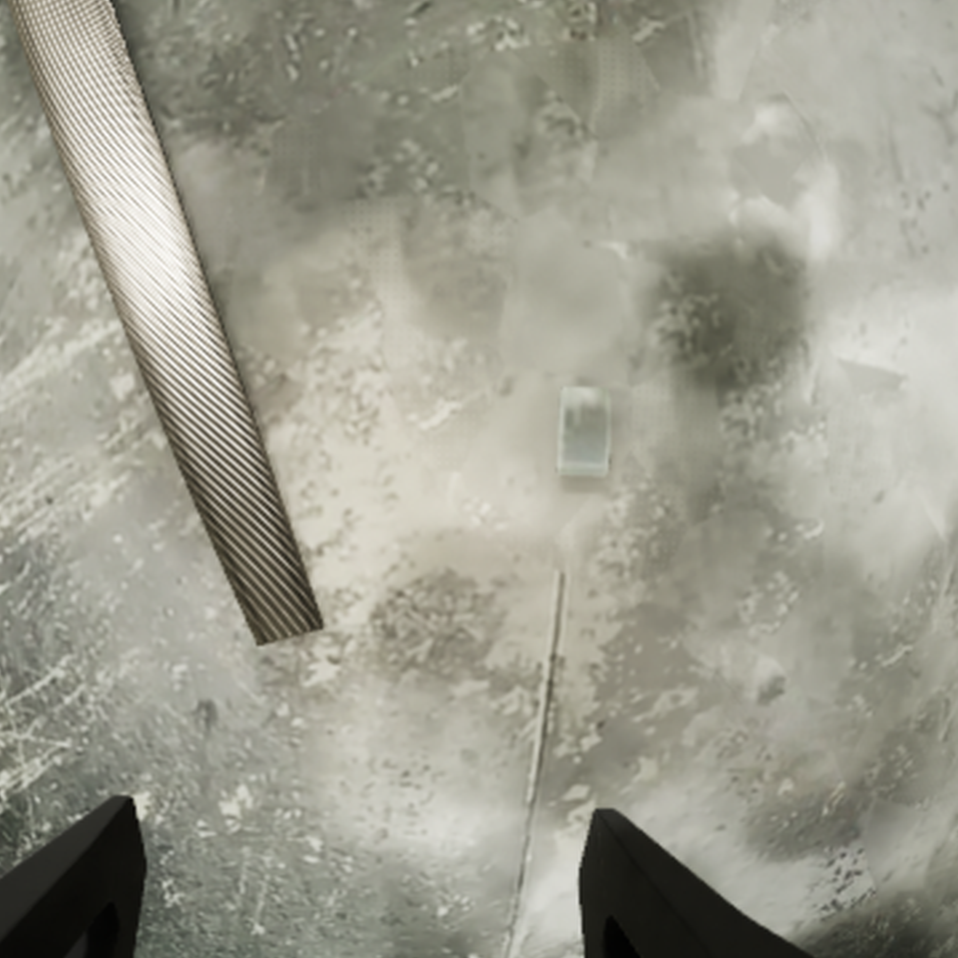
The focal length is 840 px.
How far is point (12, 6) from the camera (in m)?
0.147
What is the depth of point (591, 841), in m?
0.107
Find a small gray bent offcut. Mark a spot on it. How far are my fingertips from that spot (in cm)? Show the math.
Where the fingertips would meet: at (362, 841), depth ≈ 11.0 cm
Small gray bent offcut: at (593, 412), depth ≈ 17.2 cm
Forward = object depth - fingertip depth = 17.2 - 11.0 = 6.2 cm
Right of the fingertips ≈ 5.0 cm
Down from the fingertips ≈ -7.3 cm
Distance = sqrt(forward^2 + right^2 + down^2) = sqrt(6.2^2 + 5.0^2 + (-7.3)^2) = 10.8 cm
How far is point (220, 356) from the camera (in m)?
0.176
